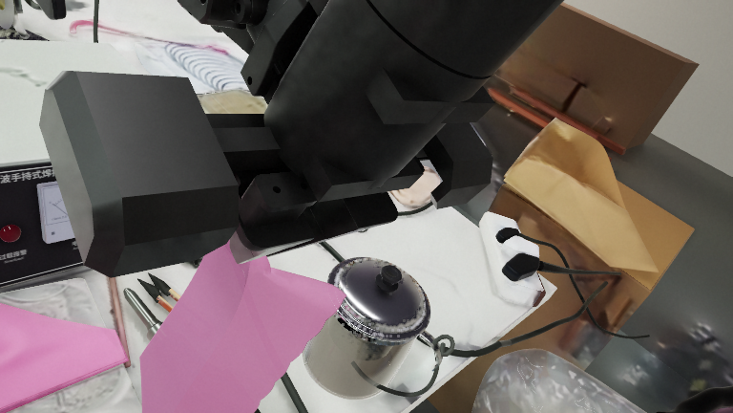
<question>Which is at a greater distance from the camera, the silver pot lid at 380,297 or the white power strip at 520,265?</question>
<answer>white power strip</answer>
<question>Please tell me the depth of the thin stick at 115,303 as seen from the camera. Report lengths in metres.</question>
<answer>0.488</answer>
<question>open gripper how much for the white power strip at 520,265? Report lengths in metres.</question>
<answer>0.080</answer>
